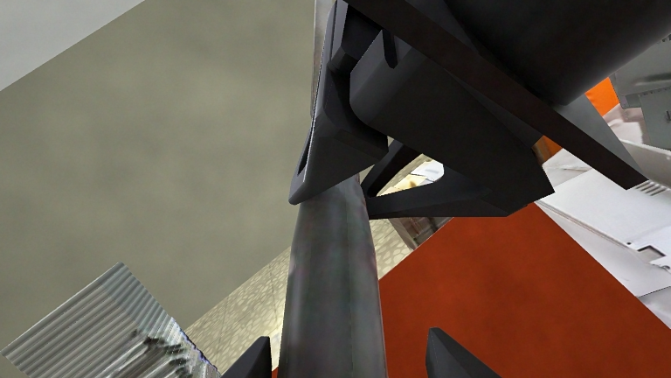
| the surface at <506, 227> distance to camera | 9.0 inches |
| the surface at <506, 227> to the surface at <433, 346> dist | 6.7 inches |
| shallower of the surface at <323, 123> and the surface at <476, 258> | the surface at <323, 123> |
